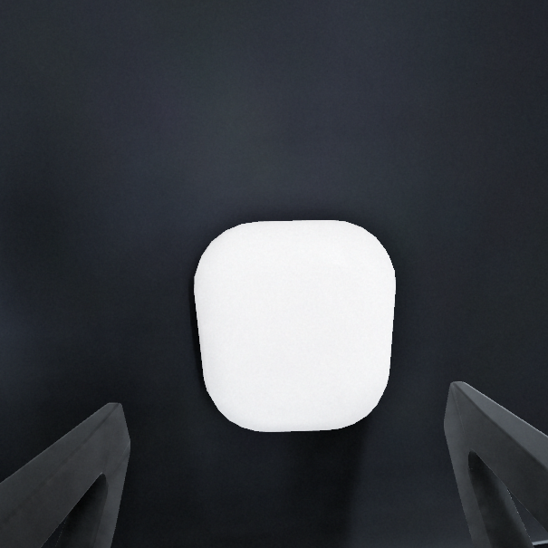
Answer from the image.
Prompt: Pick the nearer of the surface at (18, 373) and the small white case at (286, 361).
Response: the small white case at (286, 361)

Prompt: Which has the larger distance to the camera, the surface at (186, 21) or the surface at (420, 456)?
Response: the surface at (420, 456)

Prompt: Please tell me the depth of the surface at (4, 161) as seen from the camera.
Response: 12.5cm

